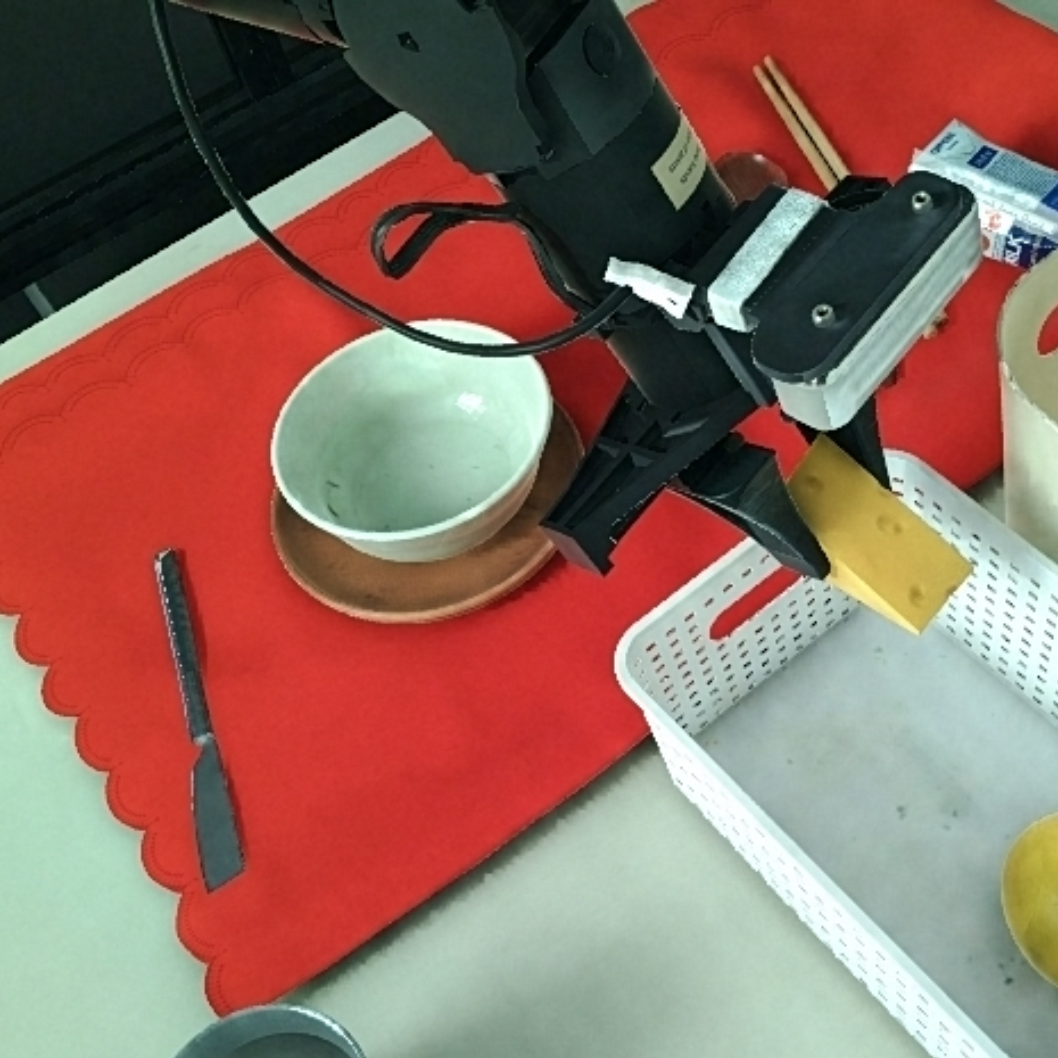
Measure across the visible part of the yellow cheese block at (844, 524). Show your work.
Physical size ≈ 7.0 cm
Edges: (789, 476), (941, 608)
Apparent size = √((941 - 789)² + (608 - 476)²) = 201 px
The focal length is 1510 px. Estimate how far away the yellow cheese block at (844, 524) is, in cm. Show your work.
Distance = focal length × physical size / apparent size = 1510 × 7.0 / 201 = 52.6 cm
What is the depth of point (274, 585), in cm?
70.0
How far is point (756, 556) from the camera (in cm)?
57.6
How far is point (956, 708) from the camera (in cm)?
61.4
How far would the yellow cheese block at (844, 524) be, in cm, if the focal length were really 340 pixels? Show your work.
Distance = focal length × physical size / apparent size = 340 × 7.0 / 201 = 11.8 cm
